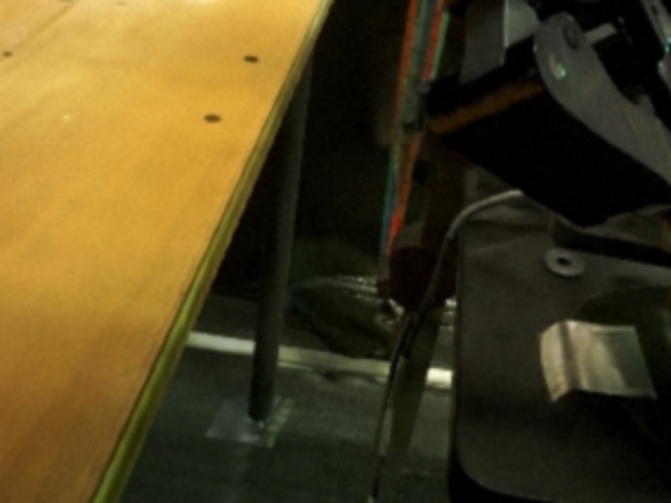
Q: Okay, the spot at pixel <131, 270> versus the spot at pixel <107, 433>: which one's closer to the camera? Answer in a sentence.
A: Depth-wise, of the spot at pixel <131, 270> and the spot at pixel <107, 433>, the nearer is the spot at pixel <107, 433>.
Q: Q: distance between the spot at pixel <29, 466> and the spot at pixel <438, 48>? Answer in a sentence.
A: The 3D distance between the spot at pixel <29, 466> and the spot at pixel <438, 48> comes to 120.5 centimeters.
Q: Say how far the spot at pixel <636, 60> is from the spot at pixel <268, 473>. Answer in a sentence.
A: The spot at pixel <636, 60> and the spot at pixel <268, 473> sit about 120.3 centimeters from each other.
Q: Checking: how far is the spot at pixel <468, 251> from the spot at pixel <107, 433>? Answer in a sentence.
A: The 3D distance between the spot at pixel <468, 251> and the spot at pixel <107, 433> comes to 18.5 centimeters.
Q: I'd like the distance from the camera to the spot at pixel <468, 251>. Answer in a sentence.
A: The spot at pixel <468, 251> appears at a camera distance of 37.3 centimeters.
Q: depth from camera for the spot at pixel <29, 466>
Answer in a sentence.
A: Relative to the camera, the spot at pixel <29, 466> sits at a depth of 24.0 centimeters.
